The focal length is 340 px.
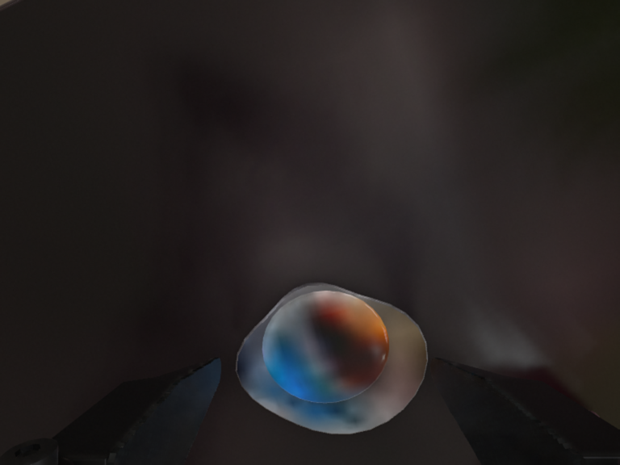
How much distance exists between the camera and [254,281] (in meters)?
0.12

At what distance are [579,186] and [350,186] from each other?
0.07m

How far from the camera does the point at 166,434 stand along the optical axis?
0.222ft

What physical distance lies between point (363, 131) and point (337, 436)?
0.375ft

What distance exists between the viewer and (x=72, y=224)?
11.0 centimetres

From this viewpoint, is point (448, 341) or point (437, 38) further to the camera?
point (448, 341)

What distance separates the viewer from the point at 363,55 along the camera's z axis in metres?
0.10

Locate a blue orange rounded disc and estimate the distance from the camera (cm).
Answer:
(330, 362), 11.8 cm

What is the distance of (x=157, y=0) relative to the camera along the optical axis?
0.09 metres

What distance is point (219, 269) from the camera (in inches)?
4.50

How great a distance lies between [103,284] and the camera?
115mm

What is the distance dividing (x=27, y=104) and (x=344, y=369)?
0.13 meters

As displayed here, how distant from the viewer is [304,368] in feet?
0.39

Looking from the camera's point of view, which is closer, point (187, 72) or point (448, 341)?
point (187, 72)

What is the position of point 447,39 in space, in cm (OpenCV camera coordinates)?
(4.0, -5.6, 9.7)

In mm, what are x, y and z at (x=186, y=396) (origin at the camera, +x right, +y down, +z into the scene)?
(-29, 38, 78)

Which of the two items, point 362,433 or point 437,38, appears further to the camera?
point 362,433
